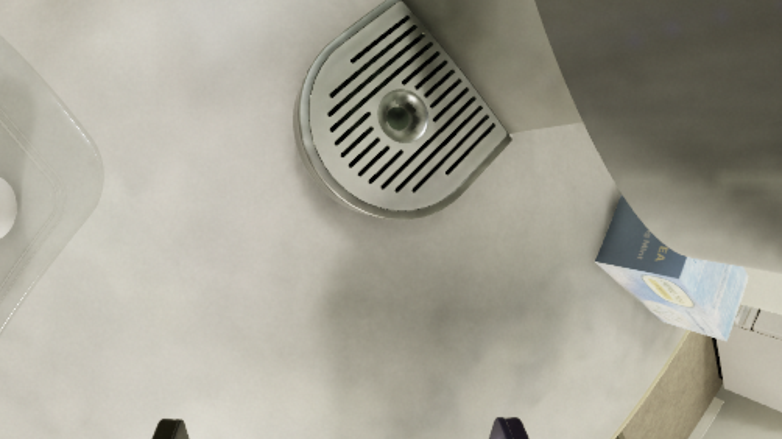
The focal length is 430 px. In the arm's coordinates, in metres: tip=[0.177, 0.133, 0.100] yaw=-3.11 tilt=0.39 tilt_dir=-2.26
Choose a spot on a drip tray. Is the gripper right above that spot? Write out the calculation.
Drip tray: at (410, 101)
Going straight down, the gripper lands at: (283, 309)
Error right in the image ~ 0.065 m
Error up in the image ~ 0.115 m
Image right, in the arm's axes = (cos(yaw), sin(yaw)) = (cos(-3.11), sin(-3.11)) = (-1.000, -0.032)
Image up, in the arm's axes = (-sin(yaw), cos(yaw)) = (0.032, -1.000)
Move = error right * image right + error up * image up = 0.065 * (-1.000, -0.032) + 0.115 * (0.032, -1.000) = (-0.061, -0.117) m
Target = tip + move = (0.177, 0.133) + (-0.061, -0.117) = (0.116, 0.016) m
Distance to move = sqrt((-0.061)**2 + (-0.117)**2) = 0.132 m
Lined up (within 0.02 m)? 0.132 >= 0.02, so no
